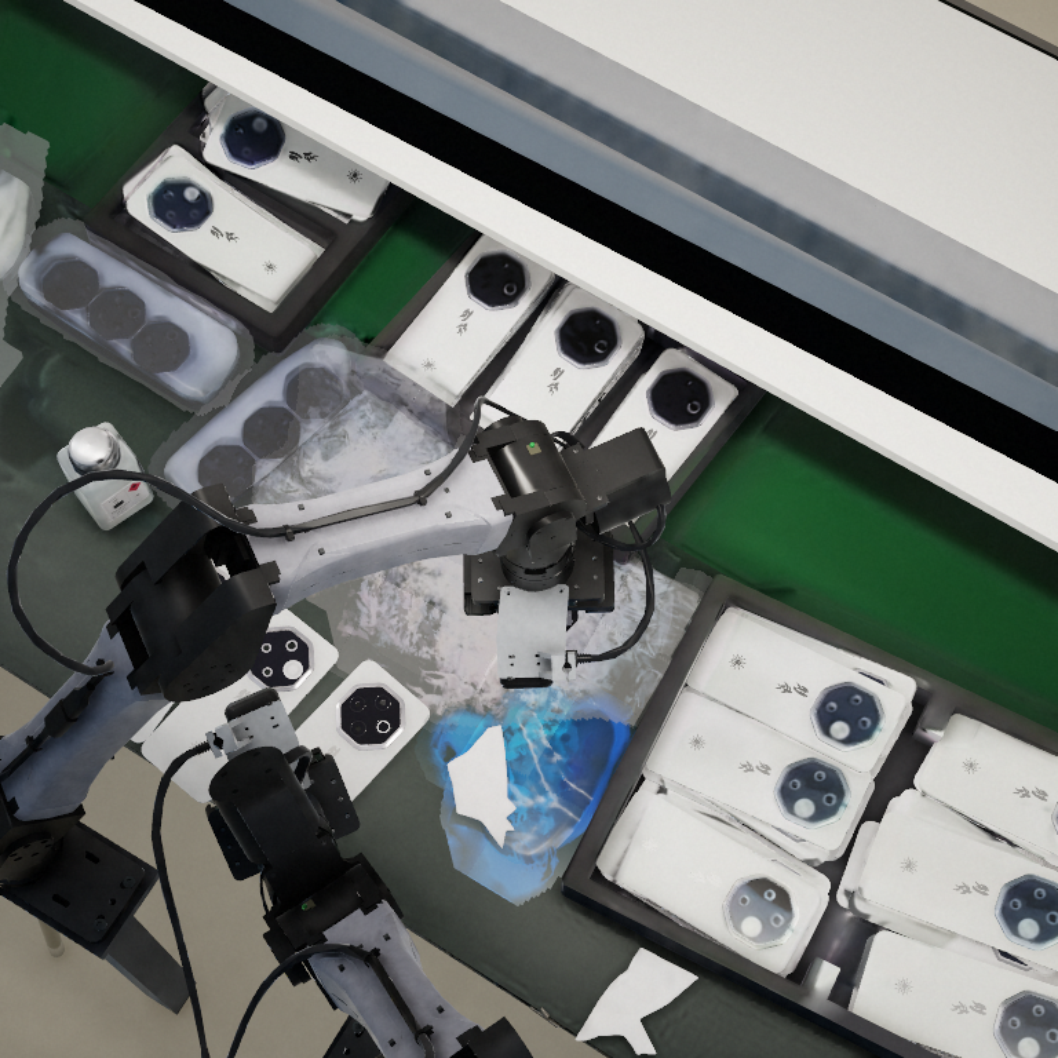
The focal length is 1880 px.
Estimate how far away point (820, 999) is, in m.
1.437
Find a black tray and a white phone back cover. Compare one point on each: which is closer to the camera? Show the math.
Black tray: pixel (124, 233), depth ≈ 168.7 cm
White phone back cover: pixel (967, 871), depth ≈ 148.8 cm
Comparison: 148.8 < 168.7
Closer: white phone back cover
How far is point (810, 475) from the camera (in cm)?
167.1
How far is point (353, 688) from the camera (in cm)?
156.4
